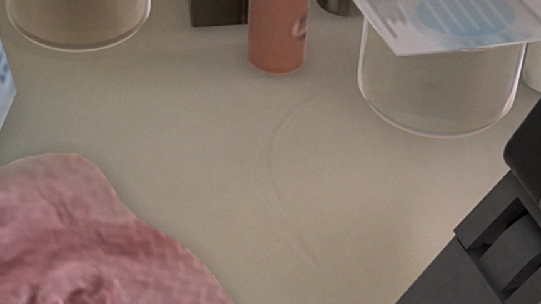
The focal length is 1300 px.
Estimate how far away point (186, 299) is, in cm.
74.9
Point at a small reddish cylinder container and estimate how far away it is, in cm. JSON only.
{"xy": [283, 13], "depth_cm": 90.4}
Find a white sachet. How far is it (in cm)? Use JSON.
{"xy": [467, 19], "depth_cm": 87.0}
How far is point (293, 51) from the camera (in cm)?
92.9
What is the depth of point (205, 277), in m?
0.77
